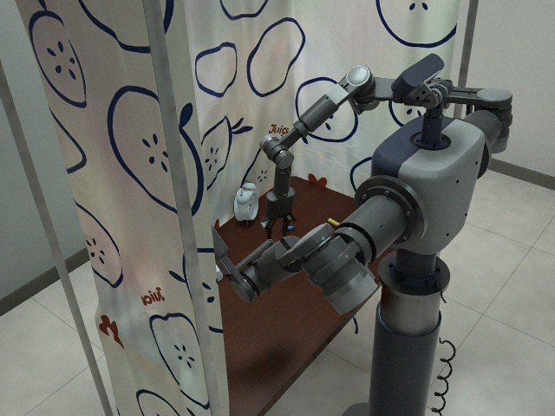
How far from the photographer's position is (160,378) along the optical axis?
1634 millimetres

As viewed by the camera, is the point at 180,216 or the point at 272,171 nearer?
the point at 180,216

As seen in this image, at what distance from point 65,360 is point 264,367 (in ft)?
4.474

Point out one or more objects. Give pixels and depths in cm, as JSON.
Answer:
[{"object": "white twin bell alarm clock", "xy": [245, 202], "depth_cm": 205.1}]

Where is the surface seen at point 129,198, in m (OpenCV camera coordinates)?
(-0.317, -0.019, 1.289)

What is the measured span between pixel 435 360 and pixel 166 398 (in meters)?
1.302

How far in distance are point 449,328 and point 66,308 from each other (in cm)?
178.5

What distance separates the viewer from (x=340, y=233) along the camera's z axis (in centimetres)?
119.9

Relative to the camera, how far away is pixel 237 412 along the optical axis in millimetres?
1495

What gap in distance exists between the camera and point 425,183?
1259 mm

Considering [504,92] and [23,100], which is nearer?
[504,92]

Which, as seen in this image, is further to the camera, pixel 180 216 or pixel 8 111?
pixel 8 111

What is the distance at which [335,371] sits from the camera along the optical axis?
2509 mm

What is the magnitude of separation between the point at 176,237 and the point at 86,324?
1.747 metres

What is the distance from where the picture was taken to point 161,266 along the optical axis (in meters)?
1.347

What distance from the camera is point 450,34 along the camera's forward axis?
66.59 inches

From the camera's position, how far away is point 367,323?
8.491 feet

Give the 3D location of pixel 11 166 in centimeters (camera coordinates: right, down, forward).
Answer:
(-116.4, -18.0, 263.9)
